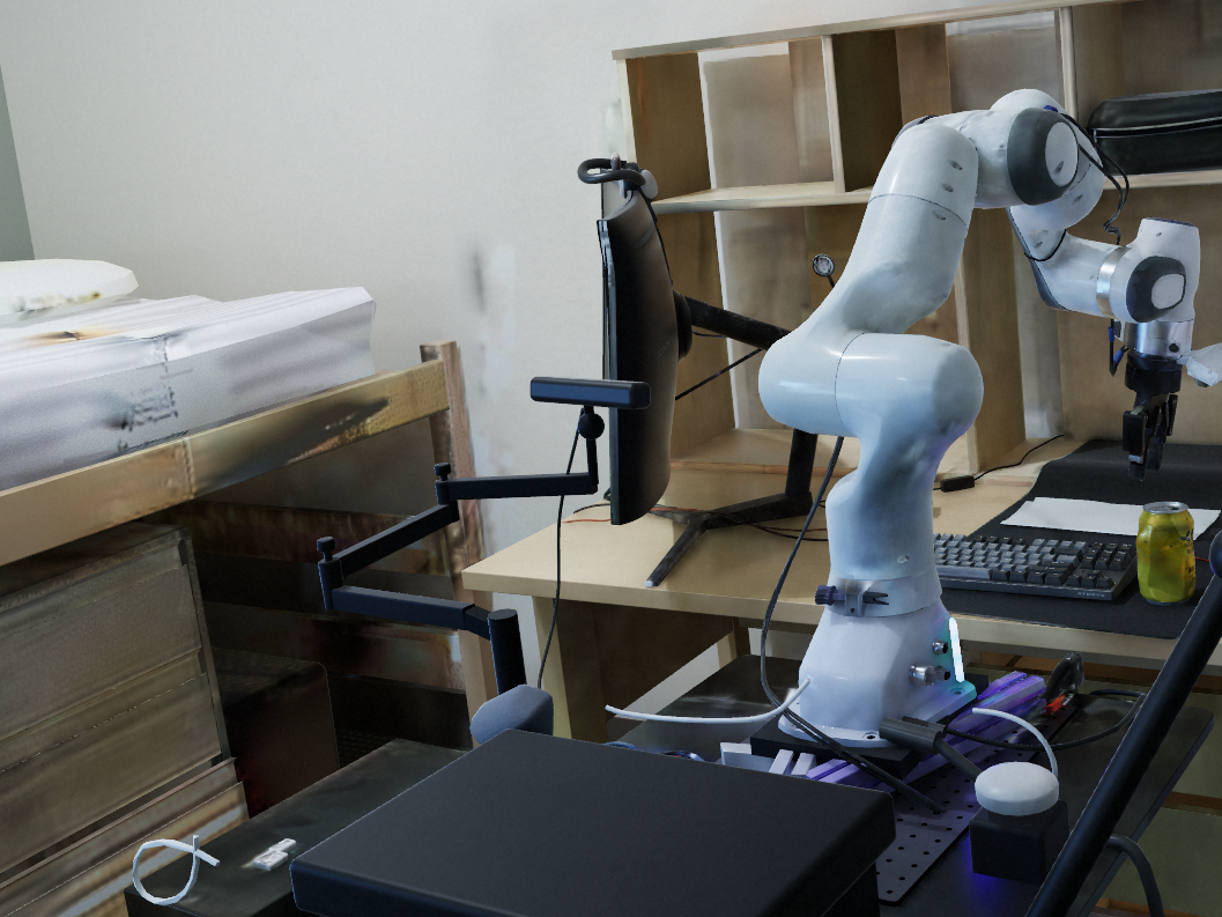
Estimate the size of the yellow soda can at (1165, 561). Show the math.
True size ≈ 12.9 cm
Opposite edges: (1165, 501), (1165, 605)
Size in pixels = 605 - 501 = 104 px
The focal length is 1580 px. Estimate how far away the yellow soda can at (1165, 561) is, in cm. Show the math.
Depth = focal length × true size / size in pixels = 1580 × 12.9 / 104 = 196.0 cm
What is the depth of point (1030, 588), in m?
2.02
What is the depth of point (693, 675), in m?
3.32
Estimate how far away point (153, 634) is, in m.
2.83
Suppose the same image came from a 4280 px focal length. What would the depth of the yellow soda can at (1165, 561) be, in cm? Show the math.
Depth = focal length × true size / size in pixels = 4280 × 12.9 / 104 = 530.9 cm
